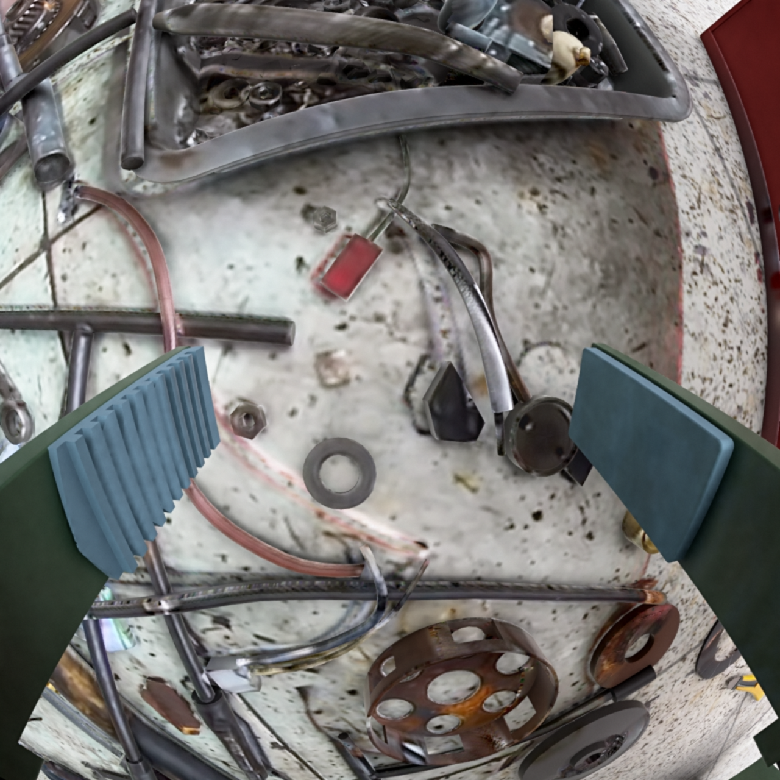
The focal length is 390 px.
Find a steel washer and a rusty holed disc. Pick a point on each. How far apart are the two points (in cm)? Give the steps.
Steel washer: pixel (349, 502), depth ~ 15.1 cm
Rusty holed disc: pixel (428, 661), depth ~ 13.6 cm
Offset across the image ~ 7.7 cm
Depth offset = 15.1 - 13.6 = 1.5 cm
Distance = sqrt(offset across the image**2 + depth offset**2) = sqrt(7.7**2 + 1.5**2) = 7.8 cm
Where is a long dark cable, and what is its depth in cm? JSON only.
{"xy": [166, 602], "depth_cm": 12.8}
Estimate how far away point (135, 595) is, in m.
0.149
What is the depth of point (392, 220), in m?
0.144
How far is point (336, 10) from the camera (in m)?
0.117
